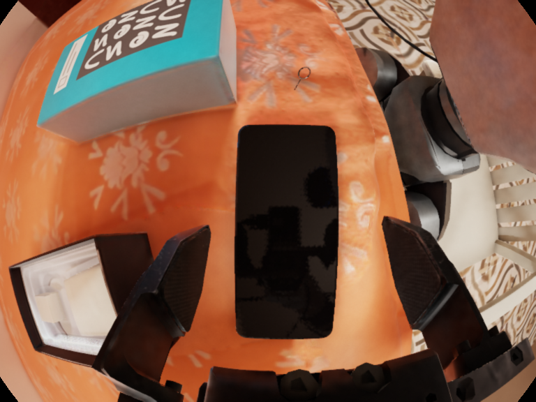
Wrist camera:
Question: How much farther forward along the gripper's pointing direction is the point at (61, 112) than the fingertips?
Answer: approximately 4.1 centimeters

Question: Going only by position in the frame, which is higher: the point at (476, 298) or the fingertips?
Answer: the fingertips

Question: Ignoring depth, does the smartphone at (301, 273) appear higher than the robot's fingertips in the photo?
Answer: no

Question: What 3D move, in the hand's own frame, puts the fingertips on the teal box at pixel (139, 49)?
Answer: 10.6 centimeters to the left, then 9.9 centimeters up, then 5.9 centimeters forward

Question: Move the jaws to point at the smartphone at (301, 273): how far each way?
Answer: 0.8 centimeters to the right, then 5.3 centimeters down

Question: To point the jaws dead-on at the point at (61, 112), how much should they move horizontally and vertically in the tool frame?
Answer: 18.3 centimeters to the left, then 6.8 centimeters up

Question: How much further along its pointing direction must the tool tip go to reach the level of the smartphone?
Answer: approximately 1.8 centimeters

